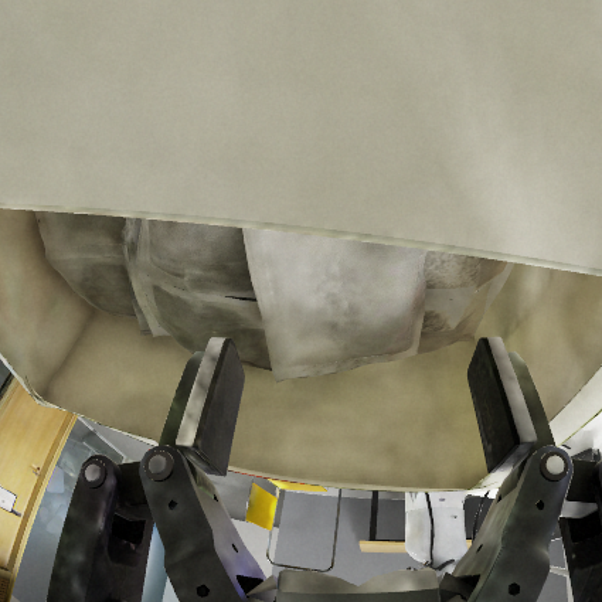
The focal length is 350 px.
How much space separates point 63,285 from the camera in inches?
7.07

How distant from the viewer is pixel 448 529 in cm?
48.3

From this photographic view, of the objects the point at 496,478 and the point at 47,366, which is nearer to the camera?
the point at 496,478

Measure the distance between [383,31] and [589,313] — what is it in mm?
109

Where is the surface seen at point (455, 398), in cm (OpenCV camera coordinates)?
(8.1, 5.4, 17.1)

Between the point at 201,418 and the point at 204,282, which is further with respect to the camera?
the point at 204,282

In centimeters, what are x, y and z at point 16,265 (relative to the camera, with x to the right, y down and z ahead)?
(-14.8, -1.4, 14.1)

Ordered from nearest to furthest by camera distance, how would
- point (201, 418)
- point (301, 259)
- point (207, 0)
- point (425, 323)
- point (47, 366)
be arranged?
1. point (207, 0)
2. point (201, 418)
3. point (301, 259)
4. point (425, 323)
5. point (47, 366)

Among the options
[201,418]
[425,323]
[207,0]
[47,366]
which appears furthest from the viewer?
[47,366]

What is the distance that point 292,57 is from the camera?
0.118 feet

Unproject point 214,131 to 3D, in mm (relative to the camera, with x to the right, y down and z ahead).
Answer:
(-13, -23, 44)

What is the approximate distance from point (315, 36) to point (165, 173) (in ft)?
0.098

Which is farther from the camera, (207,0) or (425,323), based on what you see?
(425,323)

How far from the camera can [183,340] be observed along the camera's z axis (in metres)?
0.172

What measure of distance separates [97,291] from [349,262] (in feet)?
0.496

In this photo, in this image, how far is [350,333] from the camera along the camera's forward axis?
5.07 inches

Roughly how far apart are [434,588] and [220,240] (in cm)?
12.4

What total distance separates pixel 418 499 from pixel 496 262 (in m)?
0.587

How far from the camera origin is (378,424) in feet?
0.545

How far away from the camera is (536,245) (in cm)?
4.5

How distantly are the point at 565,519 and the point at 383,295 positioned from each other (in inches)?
3.58

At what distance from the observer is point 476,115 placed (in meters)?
0.036

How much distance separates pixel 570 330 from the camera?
0.325 feet
